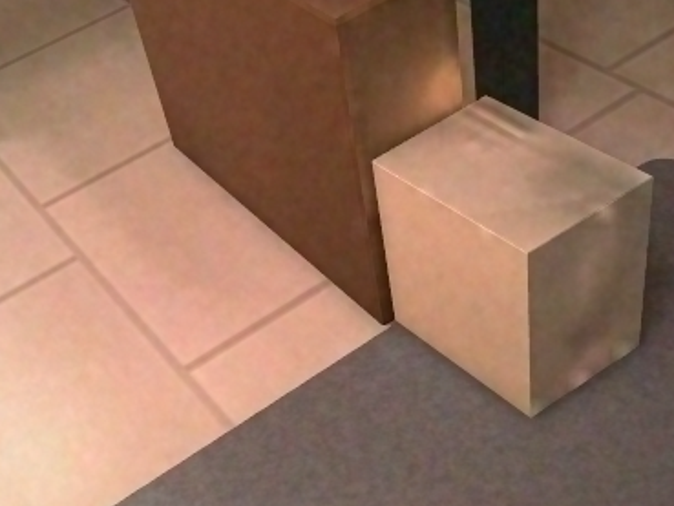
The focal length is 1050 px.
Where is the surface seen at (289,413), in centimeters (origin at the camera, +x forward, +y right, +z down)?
(94.7, -4.3, 14.6)

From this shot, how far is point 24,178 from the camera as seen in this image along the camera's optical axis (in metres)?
1.281

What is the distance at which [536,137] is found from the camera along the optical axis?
2.858 ft

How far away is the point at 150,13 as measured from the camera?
3.625 ft

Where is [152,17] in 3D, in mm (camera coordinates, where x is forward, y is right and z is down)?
(1106, -195, -249)

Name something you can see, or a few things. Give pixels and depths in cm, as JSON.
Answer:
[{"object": "small carton", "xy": [536, 282], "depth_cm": 80.1}]

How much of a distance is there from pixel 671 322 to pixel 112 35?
2.980 ft

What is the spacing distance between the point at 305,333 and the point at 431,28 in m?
0.328

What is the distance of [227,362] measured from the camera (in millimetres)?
1008

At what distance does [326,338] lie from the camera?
1.014 m

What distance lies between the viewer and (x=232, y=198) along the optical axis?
1193mm

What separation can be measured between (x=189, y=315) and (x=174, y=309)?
0.063 ft

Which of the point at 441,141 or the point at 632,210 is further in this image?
the point at 441,141

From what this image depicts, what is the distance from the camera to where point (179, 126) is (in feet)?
3.991

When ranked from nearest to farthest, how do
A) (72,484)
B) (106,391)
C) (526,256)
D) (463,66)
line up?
1. (526,256)
2. (72,484)
3. (106,391)
4. (463,66)

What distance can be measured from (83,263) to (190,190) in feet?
0.508

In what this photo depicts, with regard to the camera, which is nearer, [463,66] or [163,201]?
[163,201]

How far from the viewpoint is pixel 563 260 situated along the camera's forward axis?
0.807 meters
